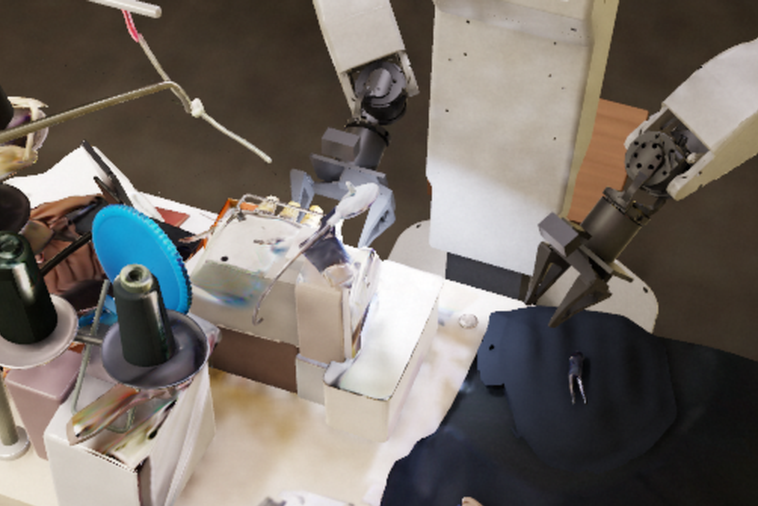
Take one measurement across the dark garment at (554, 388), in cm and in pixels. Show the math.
Physical size ≈ 23.4 cm
Edge pixels: (481, 381), (674, 400)
Size in the image = √((674 - 481)² + (400 - 381)²) = 194 px
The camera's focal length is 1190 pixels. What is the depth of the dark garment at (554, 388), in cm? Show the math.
Depth = focal length × physical size / size in the image = 1190 × 23.4 / 194 = 143.5 cm
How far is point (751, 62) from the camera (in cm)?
130.8
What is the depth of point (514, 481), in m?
1.367
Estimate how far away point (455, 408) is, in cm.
145.7
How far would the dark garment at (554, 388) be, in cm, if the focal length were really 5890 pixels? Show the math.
Depth = focal length × physical size / size in the image = 5890 × 23.4 / 194 = 710.4 cm
